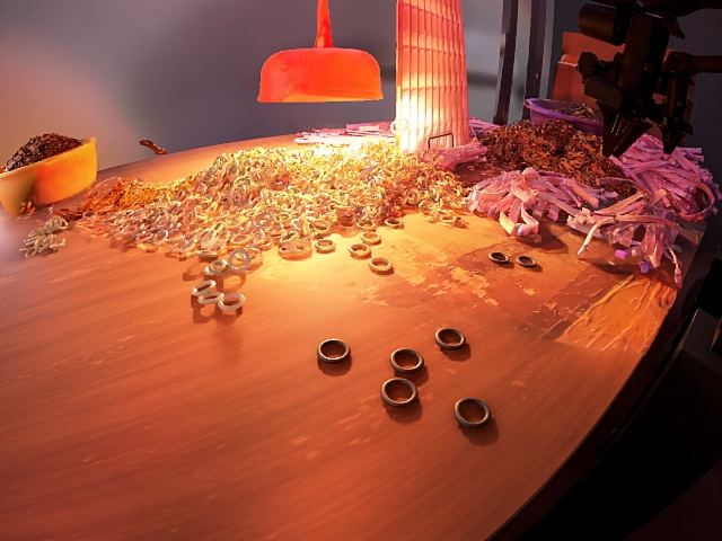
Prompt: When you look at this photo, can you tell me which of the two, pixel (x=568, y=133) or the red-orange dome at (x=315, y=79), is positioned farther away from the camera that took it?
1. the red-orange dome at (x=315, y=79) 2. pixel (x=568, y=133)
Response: 2

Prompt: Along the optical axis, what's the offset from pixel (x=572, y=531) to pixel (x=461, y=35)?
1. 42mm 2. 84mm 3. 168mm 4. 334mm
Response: 4

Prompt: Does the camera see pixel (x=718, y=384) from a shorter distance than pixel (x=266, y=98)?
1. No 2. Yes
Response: 2

